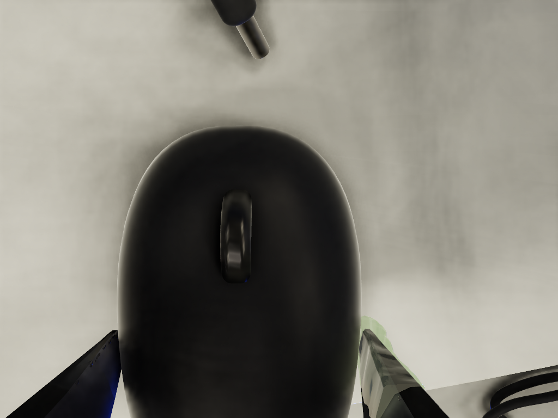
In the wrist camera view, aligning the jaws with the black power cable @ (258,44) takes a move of zero centimetres to the right and seven centimetres up.
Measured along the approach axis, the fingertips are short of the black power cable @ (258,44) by three centimetres.
